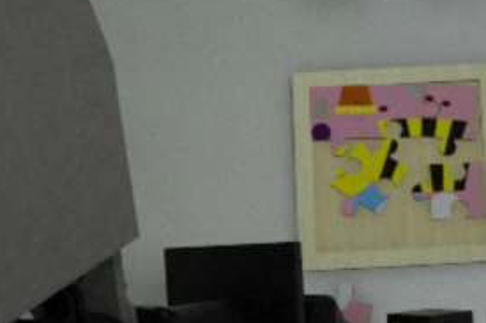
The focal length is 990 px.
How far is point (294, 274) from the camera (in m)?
0.401
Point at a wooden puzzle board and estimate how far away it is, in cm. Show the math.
Pixel: (379, 233)
Edge pixels: (393, 67), (404, 266)
Size in the image = √((404 - 393)² + (266 - 67)²) = 199 px
Actual size ≈ 10.7 cm
Distance = focal length · actual size / size in the image = 990 · 10.7 / 199 = 53.2 cm
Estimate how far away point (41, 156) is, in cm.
26.6
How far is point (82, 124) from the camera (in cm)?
28.0
